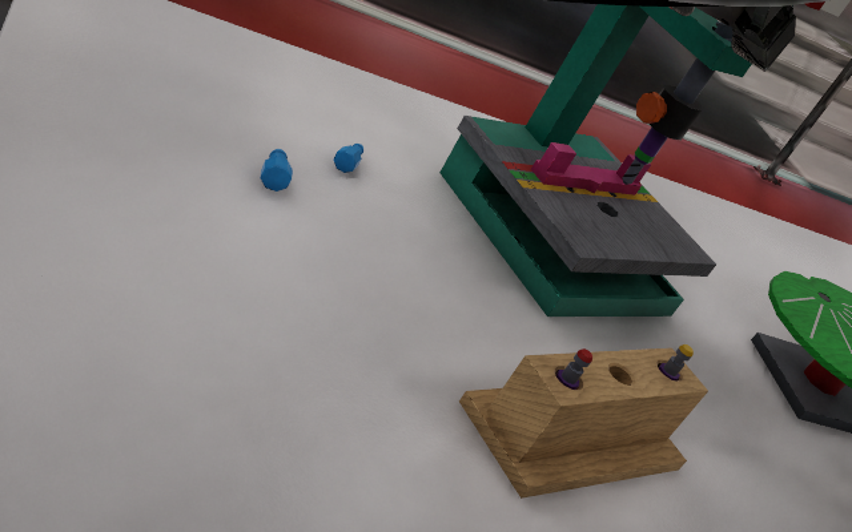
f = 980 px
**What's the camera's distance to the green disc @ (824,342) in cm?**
66.7 cm

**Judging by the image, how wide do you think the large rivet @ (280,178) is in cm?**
2.3 cm

